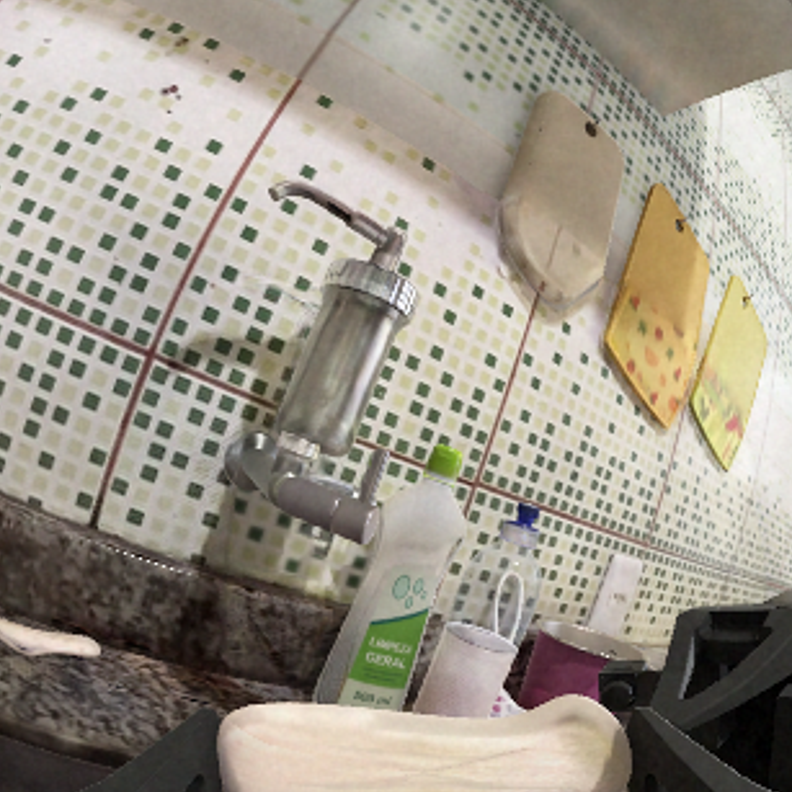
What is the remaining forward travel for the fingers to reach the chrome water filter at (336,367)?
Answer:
~24.6 centimeters
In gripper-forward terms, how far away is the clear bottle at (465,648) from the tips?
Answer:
~19.1 centimeters
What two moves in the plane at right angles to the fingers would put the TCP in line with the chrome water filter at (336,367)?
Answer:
5.5 centimeters to the left, 2.5 centimeters up
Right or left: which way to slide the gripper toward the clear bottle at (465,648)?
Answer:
Right
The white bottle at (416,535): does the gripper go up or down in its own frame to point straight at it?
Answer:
Down
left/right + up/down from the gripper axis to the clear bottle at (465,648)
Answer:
2.9 centimeters to the right, 15.8 centimeters down
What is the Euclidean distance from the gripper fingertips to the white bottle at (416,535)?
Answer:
~27.3 centimeters
